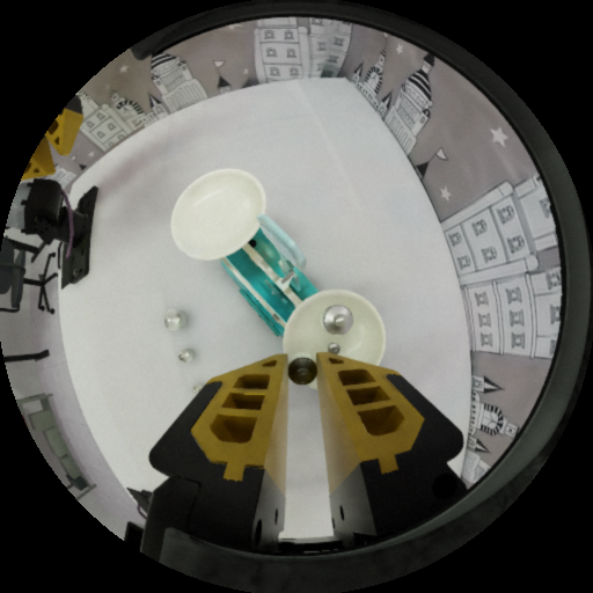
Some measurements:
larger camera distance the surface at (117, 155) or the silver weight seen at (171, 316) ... the surface at (117, 155)
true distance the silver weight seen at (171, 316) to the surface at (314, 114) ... 36 cm
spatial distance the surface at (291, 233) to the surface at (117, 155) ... 45 cm
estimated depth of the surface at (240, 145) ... 24 cm
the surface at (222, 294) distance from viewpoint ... 22 cm
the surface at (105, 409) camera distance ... 21 cm
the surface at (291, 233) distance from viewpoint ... 23 cm
